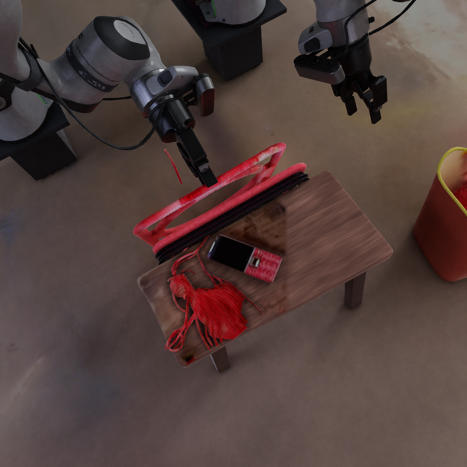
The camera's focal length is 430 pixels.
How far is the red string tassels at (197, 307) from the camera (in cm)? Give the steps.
Physical size ~ 15.2 cm
Opposite edges: (171, 269), (221, 341)
Size in the image = sqrt((221 - 171)**2 + (341 - 269)**2) = 88 px
Depth = focal length * physical size / size in the image = 430 * 15.2 / 88 = 74.3 cm
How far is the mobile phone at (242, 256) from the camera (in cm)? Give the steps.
Physical size ~ 12.0 cm
Opposite edges: (212, 245), (277, 270)
Size in the image = sqrt((277 - 212)**2 + (270 - 245)**2) = 70 px
Depth = focal length * physical size / size in the image = 430 * 12.0 / 70 = 73.7 cm
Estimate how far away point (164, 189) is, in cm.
117.6
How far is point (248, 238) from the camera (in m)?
0.766
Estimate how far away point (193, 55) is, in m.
1.352
